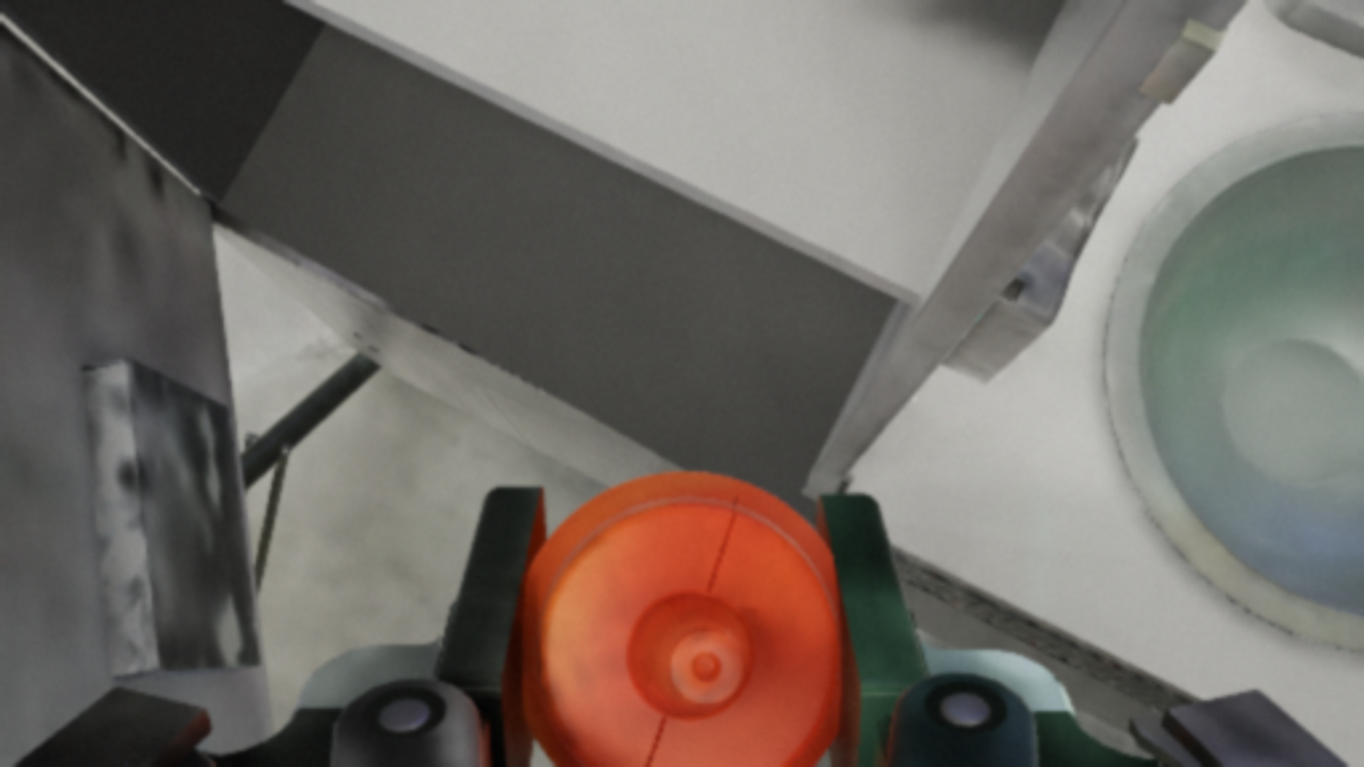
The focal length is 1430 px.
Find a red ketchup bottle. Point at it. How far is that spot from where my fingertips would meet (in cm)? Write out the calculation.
Where the fingertips would meet: pixel (684, 565), depth ≈ 16.5 cm
Red ketchup bottle: pixel (728, 677), depth ≈ 11.8 cm
Forward = object depth − fingertip depth = 11.8 − 16.5 = -4.7 cm
Right of the fingertips ≈ 0.4 cm
Down from the fingertips ≈ 0.3 cm
Distance = √(forward² + right² + down²) = √((-4.7)² + 0.4² + 0.3²) = 4.7 cm
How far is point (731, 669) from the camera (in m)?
0.119
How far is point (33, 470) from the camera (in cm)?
34.6
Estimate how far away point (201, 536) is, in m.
0.421
